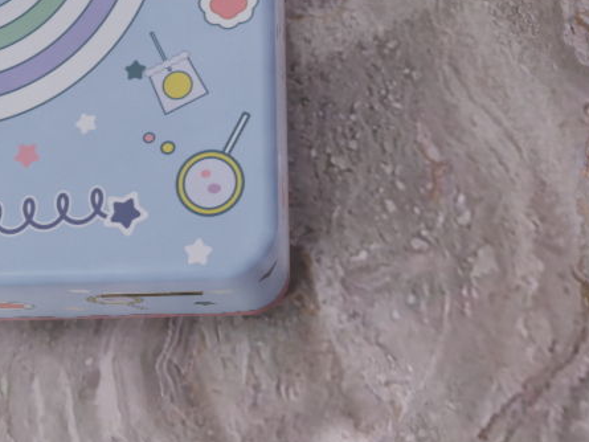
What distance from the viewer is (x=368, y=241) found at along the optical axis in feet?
0.981

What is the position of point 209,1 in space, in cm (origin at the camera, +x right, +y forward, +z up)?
(-2.3, 24.1, 5.8)

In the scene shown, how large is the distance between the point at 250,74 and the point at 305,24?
9.2 cm

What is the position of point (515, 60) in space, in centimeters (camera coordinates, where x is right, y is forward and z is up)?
(7.3, 31.2, 5.3)

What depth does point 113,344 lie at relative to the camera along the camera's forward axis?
29.5 centimetres

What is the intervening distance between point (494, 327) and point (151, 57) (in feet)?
0.448

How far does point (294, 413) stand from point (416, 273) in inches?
2.35

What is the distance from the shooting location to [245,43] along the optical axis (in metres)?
0.237

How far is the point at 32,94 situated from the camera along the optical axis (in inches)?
9.36

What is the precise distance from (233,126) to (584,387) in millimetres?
138

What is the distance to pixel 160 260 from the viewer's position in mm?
224

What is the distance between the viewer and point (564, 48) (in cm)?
31.2

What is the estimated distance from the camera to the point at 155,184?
0.752 ft

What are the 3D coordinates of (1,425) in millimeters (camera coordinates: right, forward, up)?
(-98, 291, -68)

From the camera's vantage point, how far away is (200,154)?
0.230 meters

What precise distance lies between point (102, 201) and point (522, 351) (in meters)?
0.141

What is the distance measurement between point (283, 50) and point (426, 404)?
124mm

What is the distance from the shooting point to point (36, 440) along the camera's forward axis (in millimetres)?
289
